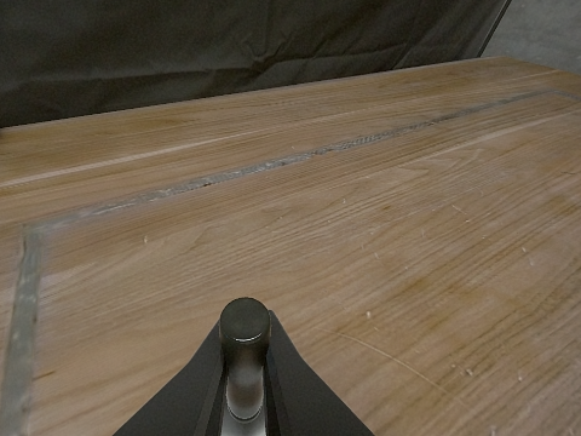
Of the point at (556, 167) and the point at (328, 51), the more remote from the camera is the point at (328, 51).
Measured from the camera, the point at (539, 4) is 88.8 cm away.
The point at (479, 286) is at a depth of 27.4 cm.
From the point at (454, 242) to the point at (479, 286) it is 5.2 cm.
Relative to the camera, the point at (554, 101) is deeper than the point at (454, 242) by 36.7 cm.
